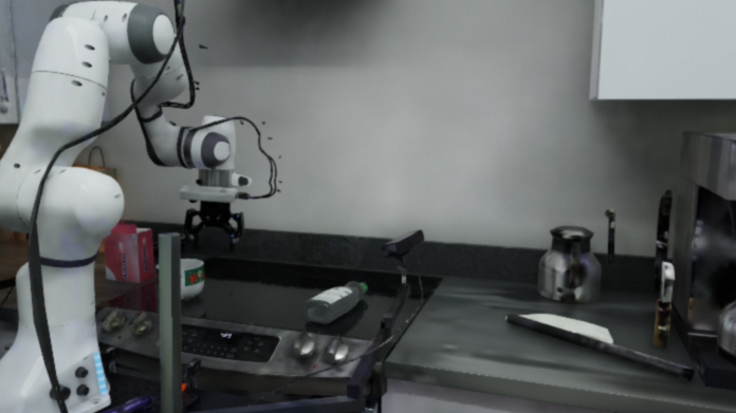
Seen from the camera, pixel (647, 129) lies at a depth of 1.6 m.
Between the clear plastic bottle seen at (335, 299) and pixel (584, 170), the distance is 0.8 m.
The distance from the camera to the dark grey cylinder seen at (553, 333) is 1.3 m.
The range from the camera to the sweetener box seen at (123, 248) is 1.7 m.
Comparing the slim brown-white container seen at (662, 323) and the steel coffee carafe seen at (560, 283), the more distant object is the steel coffee carafe.
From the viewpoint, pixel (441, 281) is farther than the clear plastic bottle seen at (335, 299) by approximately 0.4 m.
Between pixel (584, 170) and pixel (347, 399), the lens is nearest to pixel (347, 399).
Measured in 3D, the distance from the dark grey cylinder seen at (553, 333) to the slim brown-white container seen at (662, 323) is 0.2 m.
